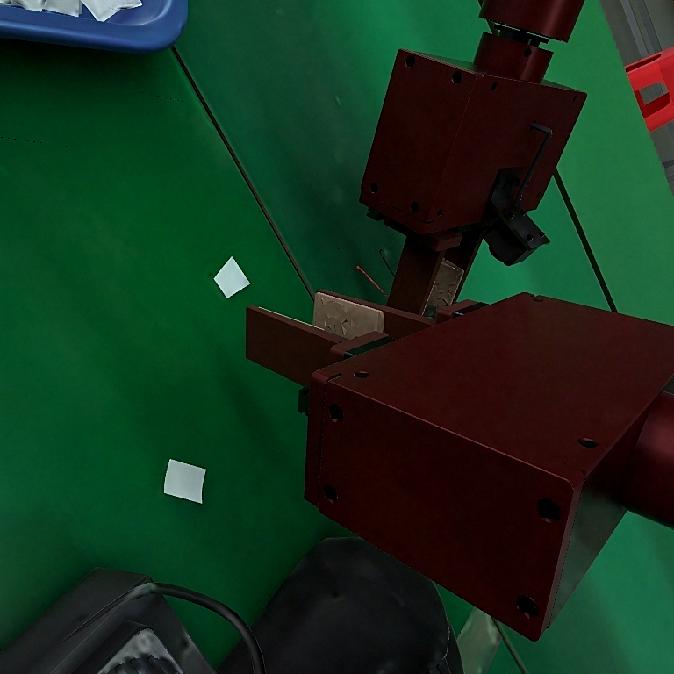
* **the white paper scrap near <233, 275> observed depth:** 30.6 centimeters
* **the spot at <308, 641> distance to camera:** 25.6 centimeters
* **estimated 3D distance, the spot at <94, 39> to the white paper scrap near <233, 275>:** 12.1 centimeters
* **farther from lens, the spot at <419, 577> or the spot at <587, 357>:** the spot at <419, 577>
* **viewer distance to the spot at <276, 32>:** 37.2 centimeters
